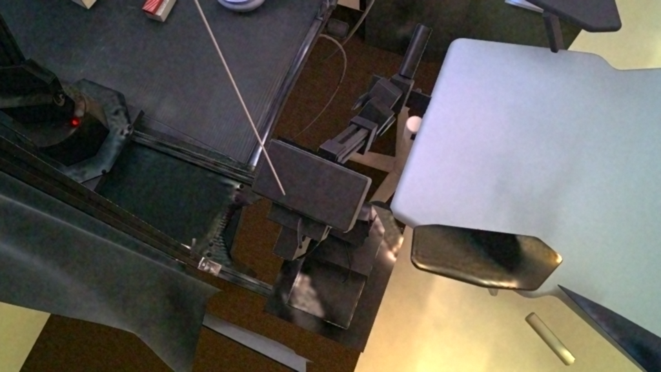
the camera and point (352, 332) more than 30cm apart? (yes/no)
Yes
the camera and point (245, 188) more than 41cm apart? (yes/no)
Yes
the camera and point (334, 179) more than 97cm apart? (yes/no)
No
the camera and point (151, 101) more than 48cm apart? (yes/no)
Yes
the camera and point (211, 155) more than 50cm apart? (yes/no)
Yes
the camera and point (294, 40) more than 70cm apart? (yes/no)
Yes
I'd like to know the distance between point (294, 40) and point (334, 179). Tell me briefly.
My estimate is 60.2cm.
